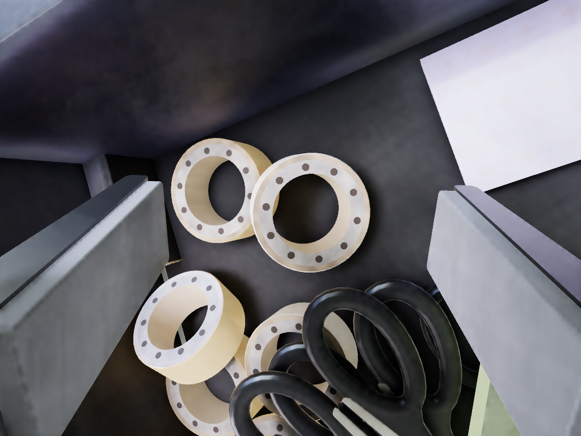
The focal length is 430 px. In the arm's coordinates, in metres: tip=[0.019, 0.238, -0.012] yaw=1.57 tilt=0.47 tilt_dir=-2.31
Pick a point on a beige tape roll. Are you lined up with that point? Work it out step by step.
Beige tape roll: at (337, 175)
Going straight down, the gripper lands at: (362, 211)
Error right in the picture ≈ -0.008 m
Error up in the picture ≈ 0.012 m
Picture right, in the arm's axes = (cos(yaw), sin(yaw)) = (cos(1.57), sin(1.57)) = (0.001, 1.000)
Picture up, in the arm's axes = (-sin(yaw), cos(yaw)) = (-1.000, 0.001)
Move = error right * picture right + error up * picture up = -0.008 * (0.001, 1.000) + 0.012 * (-1.000, 0.001) = (-0.012, -0.008) m
New position = tip + move = (0.019, 0.238) + (-0.012, -0.008) = (0.007, 0.230) m
Distance to move = sqrt((-0.012)^2 + (-0.008)^2) = 0.014 m
Lined up (within 0.02 m)? 0.014 < 0.02, so yes
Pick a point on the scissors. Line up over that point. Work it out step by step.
Scissors: at (433, 407)
Going straight down, the gripper lands at: (362, 211)
Error right in the picture ≈ 0.027 m
Error up in the picture ≈ -0.064 m
Picture right, in the arm's axes = (cos(yaw), sin(yaw)) = (cos(1.57), sin(1.57)) = (0.001, 1.000)
Picture up, in the arm's axes = (-sin(yaw), cos(yaw)) = (-1.000, 0.001)
Move = error right * picture right + error up * picture up = 0.027 * (0.001, 1.000) + (-0.064) * (-1.000, 0.001) = (0.064, 0.027) m
New position = tip + move = (0.019, 0.238) + (0.064, 0.027) = (0.083, 0.265) m
Distance to move = sqrt(0.064^2 + 0.027^2) = 0.069 m
Lined up already (within 0.02 m)? 0.069 >= 0.02, so no
